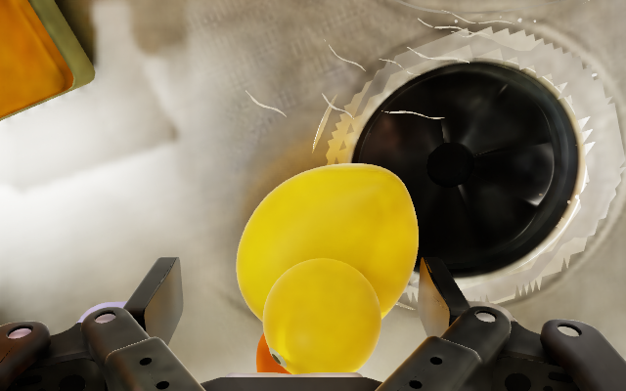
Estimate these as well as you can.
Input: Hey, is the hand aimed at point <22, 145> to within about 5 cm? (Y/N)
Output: N
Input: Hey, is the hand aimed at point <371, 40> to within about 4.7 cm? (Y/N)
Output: N
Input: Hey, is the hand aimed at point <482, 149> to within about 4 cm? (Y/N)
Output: N
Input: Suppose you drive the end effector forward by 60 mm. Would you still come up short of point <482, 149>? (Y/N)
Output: N
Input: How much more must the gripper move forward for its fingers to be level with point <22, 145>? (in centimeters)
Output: 1.1 cm
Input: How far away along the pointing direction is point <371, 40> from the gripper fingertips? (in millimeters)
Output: 9 mm
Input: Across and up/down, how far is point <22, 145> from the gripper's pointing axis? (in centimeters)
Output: left 10.4 cm; up 4.4 cm
